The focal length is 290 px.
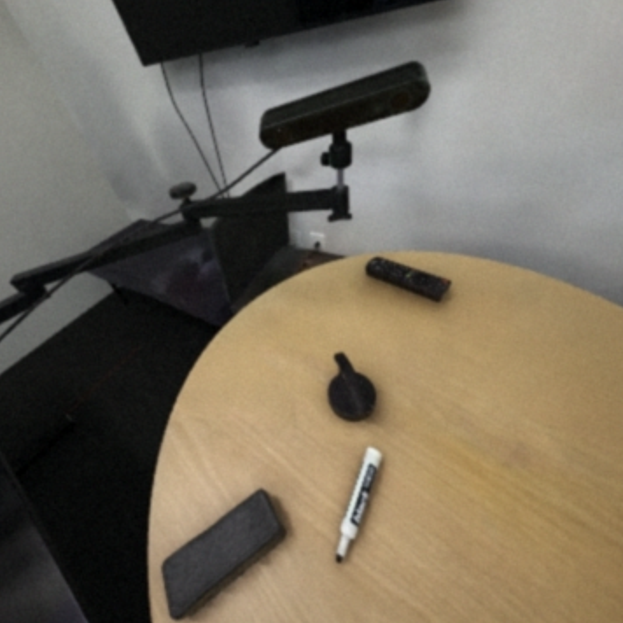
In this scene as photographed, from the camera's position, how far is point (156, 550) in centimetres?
33.6

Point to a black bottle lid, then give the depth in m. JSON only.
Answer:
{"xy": [350, 408], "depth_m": 0.413}

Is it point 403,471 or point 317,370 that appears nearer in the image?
point 403,471

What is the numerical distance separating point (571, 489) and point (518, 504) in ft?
0.199

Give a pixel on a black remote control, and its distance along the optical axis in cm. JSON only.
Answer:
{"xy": [382, 273], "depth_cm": 58.7}

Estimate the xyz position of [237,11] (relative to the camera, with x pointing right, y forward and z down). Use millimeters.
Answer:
(-195, 638, -761)

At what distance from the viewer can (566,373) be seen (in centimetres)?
44.8

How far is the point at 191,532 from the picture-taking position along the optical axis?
34.6cm

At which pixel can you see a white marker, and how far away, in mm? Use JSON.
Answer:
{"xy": [352, 517], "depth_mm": 336}

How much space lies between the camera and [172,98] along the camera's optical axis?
95.5 centimetres

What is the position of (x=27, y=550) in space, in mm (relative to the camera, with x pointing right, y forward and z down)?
(-349, 332, 286)

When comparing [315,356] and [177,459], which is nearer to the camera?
[177,459]

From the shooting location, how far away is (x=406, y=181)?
33.83 inches

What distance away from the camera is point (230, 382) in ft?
1.565

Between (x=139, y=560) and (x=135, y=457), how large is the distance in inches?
12.71

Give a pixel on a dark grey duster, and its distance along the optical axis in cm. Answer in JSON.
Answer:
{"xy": [230, 545], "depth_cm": 31.4}

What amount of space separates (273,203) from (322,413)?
306mm

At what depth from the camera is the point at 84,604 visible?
0.308 metres

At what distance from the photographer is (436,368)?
1.534ft

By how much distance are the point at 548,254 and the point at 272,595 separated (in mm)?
977
